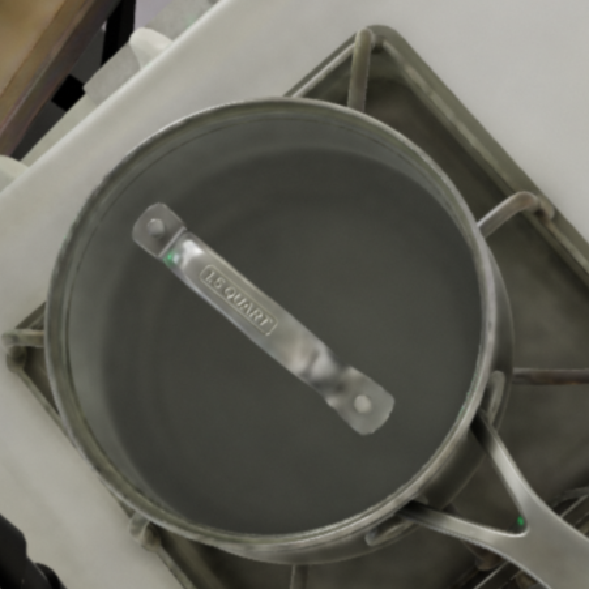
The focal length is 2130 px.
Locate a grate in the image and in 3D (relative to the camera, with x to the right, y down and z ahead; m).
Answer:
(554, 378), at (0.103, 0.033, 0.845)

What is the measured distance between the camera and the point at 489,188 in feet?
3.026

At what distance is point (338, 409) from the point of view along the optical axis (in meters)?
0.760

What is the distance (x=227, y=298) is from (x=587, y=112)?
0.748 feet

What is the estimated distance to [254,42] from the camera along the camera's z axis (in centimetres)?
92.9

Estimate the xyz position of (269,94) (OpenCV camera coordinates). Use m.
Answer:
(-0.011, -0.087, 0.931)

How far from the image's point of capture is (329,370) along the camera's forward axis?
749 millimetres

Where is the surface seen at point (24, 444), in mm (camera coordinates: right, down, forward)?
(-117, 65, 926)

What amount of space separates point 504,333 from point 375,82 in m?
0.175

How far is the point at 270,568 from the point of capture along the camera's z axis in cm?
91.3

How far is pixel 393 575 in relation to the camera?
0.901 metres

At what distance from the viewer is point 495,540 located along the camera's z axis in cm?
74.6

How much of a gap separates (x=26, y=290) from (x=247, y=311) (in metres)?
0.221

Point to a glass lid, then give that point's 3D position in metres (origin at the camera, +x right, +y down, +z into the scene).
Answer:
(246, 332), at (-0.017, 0.013, 0.741)

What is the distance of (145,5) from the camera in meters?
1.935

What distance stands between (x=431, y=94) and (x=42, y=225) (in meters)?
0.179

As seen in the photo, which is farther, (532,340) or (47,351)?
(532,340)
